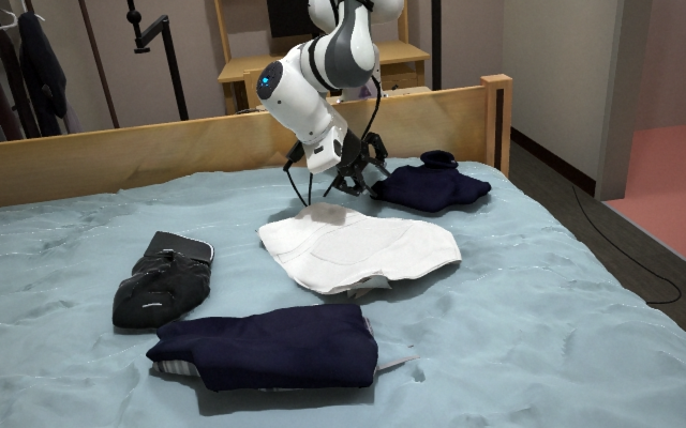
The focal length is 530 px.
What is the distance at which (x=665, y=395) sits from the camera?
1.960ft

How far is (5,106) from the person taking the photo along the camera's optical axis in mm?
2011

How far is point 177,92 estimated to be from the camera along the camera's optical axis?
1495mm

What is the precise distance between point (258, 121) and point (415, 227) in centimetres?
53.7

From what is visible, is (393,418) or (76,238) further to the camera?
(76,238)

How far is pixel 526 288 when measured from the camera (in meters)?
0.81

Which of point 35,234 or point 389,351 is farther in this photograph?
point 35,234

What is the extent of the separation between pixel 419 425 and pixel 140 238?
2.388 ft

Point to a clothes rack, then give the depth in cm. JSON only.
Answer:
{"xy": [47, 96], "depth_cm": 205.2}

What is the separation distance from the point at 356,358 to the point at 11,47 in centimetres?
205.7

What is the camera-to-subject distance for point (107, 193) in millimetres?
1341

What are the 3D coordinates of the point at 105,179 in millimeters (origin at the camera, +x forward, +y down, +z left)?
(1326, -87, 593)

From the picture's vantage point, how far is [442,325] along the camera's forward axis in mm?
753

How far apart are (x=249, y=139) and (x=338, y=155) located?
43.1 centimetres

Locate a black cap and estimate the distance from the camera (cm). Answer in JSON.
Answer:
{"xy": [139, 301], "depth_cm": 82.1}

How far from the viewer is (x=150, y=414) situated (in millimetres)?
640

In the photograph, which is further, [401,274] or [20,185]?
[20,185]

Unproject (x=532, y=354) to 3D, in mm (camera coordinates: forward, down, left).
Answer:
(689, 183, -246)

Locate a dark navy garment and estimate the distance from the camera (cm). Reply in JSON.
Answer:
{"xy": [424, 195], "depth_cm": 110.5}

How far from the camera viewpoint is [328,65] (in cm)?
90.5
